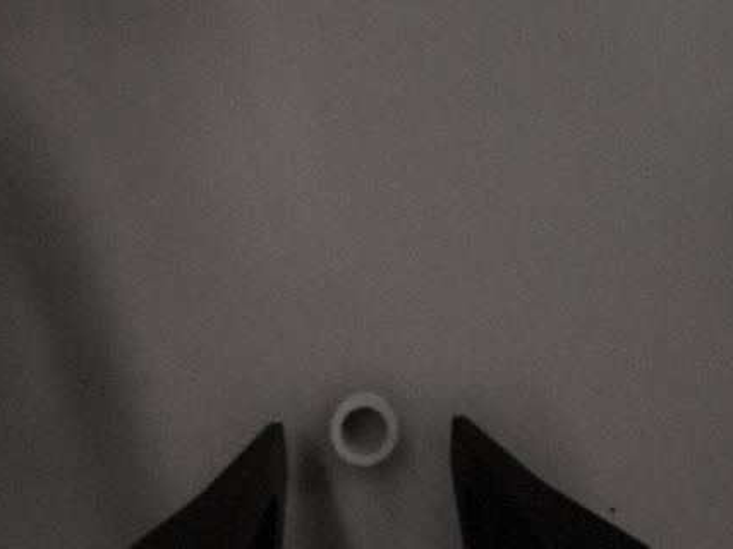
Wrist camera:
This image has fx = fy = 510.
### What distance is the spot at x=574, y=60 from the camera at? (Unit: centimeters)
From the viewpoint of this photo, the spot at x=574, y=60 is 14 centimeters away.

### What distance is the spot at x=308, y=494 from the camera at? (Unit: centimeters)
From the viewpoint of this photo, the spot at x=308, y=494 is 13 centimeters away.

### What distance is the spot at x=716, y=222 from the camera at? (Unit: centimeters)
From the viewpoint of this photo, the spot at x=716, y=222 is 14 centimeters away.

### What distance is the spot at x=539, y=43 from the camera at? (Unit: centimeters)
From the viewpoint of this photo, the spot at x=539, y=43 is 14 centimeters away.

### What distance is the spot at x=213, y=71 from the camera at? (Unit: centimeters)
From the viewpoint of this photo, the spot at x=213, y=71 is 14 centimeters away.

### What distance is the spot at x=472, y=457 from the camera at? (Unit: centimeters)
From the viewpoint of this photo, the spot at x=472, y=457 is 9 centimeters away.

